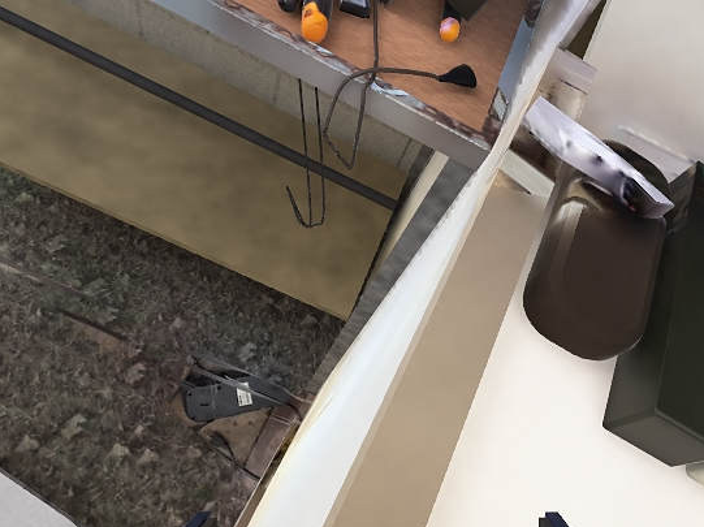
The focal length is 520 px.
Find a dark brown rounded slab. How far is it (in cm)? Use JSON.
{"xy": [594, 316], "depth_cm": 37.6}
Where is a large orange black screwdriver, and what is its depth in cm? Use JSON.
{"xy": [312, 12], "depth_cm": 50.7}
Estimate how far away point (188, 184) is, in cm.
120.7
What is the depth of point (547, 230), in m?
0.431
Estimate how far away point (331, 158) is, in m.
1.370
